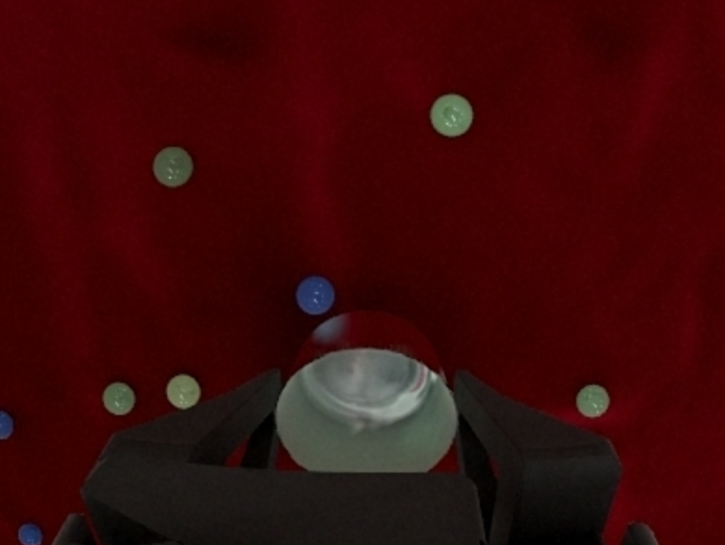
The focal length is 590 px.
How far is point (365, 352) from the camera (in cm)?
18.9
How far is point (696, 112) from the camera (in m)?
0.195
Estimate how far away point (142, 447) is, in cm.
9.9
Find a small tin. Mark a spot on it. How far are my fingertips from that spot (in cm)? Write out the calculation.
Where the fingertips would meet: pixel (367, 387), depth ≈ 17.7 cm
Small tin: pixel (333, 397), depth ≈ 19.5 cm
Ahead = object depth − fingertip depth = 19.5 − 17.7 = 1.8 cm
Right of the fingertips ≈ -1.2 cm
Down from the fingertips ≈ 0.9 cm
Total distance = √(ahead² + right² + down²) = √(1.8² + (-1.2)² + 0.9²) = 2.3 cm
